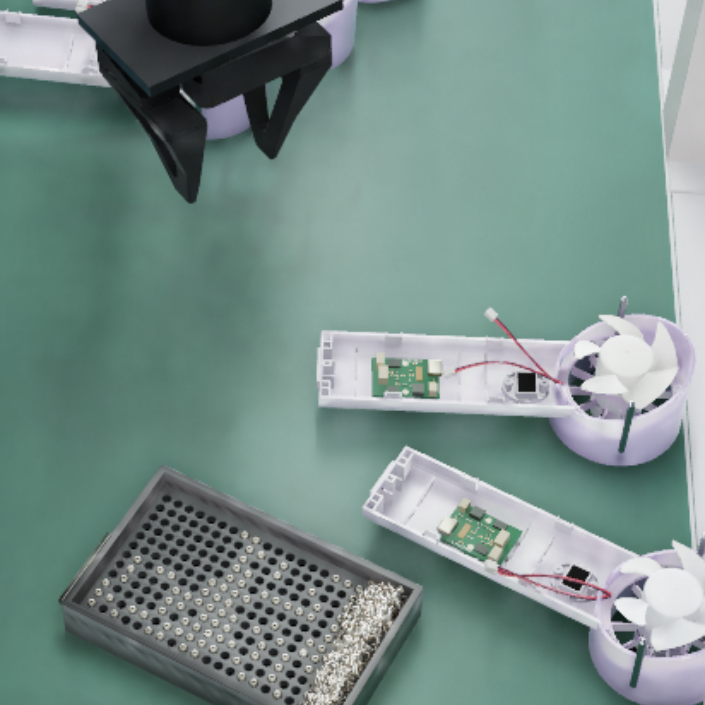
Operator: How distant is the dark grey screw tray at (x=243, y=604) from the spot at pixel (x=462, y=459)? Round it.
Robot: About 14 cm
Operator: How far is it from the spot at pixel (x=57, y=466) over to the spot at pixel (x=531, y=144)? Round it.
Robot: About 32 cm
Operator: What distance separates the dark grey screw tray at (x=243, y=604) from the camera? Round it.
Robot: About 97 cm
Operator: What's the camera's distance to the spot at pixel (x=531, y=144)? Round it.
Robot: About 117 cm
